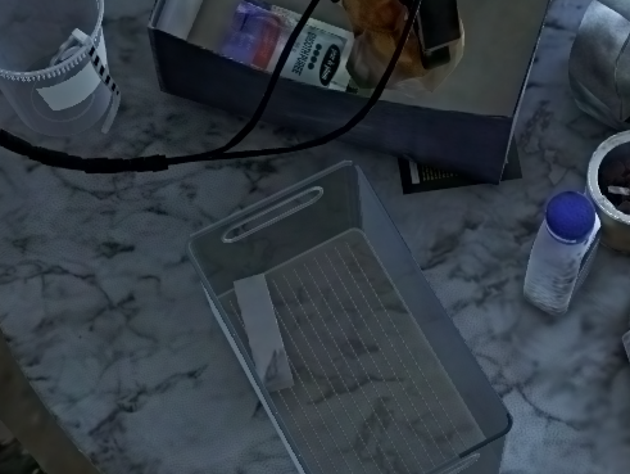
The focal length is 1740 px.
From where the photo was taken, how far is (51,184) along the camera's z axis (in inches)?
59.16

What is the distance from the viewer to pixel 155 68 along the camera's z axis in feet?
4.846

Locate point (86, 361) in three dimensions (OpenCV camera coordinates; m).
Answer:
(-0.185, 0.101, 1.437)

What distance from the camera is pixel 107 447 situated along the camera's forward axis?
55.40 inches

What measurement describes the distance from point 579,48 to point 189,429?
0.443 metres

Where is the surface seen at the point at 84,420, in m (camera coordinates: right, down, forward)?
(-0.184, 0.147, 1.417)

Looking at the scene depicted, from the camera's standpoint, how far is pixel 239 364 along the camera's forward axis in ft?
4.687

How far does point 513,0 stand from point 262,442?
45.7cm

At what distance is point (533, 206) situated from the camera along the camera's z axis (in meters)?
1.469

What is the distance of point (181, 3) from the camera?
1489 mm

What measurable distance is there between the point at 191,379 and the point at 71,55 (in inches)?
11.03

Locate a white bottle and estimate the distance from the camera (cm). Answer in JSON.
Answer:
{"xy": [548, 284], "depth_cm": 136.5}

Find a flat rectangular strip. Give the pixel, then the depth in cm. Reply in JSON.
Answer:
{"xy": [254, 297], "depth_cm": 142.9}

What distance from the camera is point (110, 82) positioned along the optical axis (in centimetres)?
143.5

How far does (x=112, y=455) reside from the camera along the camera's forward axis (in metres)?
1.404

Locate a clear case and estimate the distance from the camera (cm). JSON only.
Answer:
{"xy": [367, 423], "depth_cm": 139.8}
